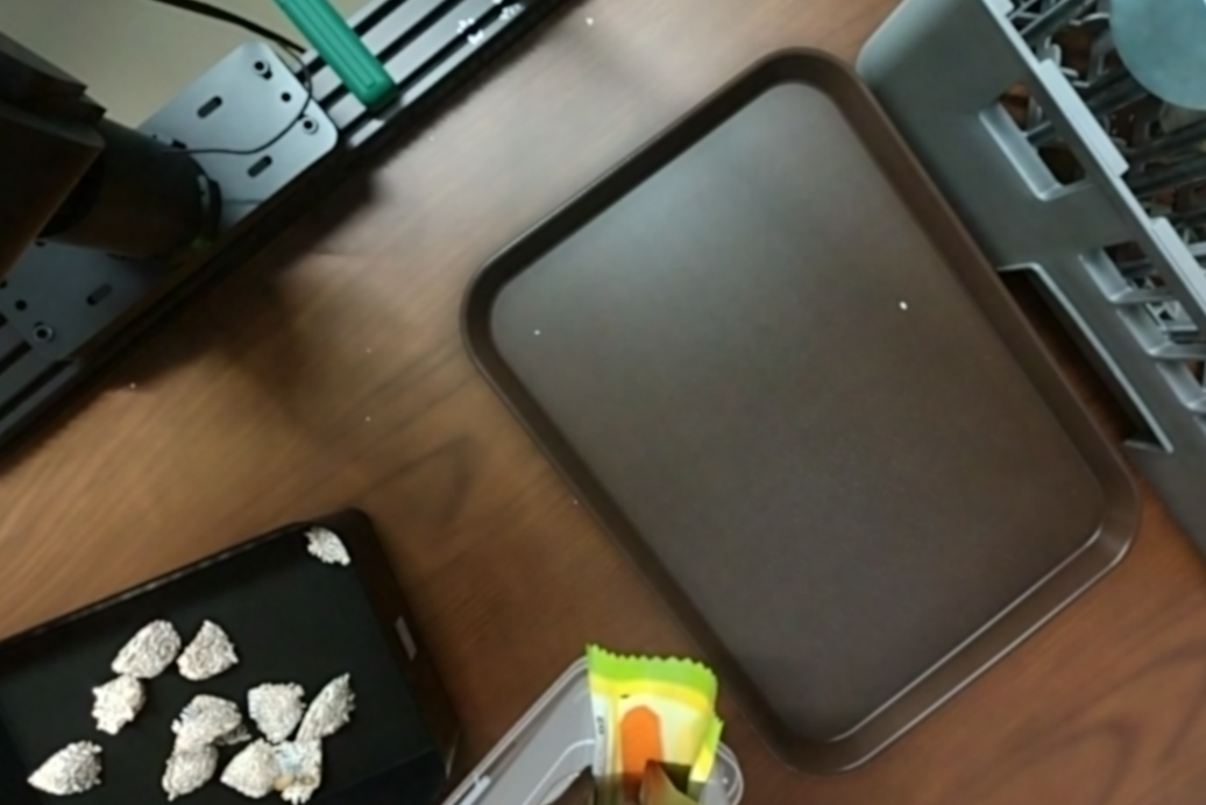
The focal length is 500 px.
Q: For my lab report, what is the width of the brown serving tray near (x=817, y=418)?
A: approx. 41.7 cm
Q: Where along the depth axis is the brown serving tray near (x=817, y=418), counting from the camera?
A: approx. 33.3 cm
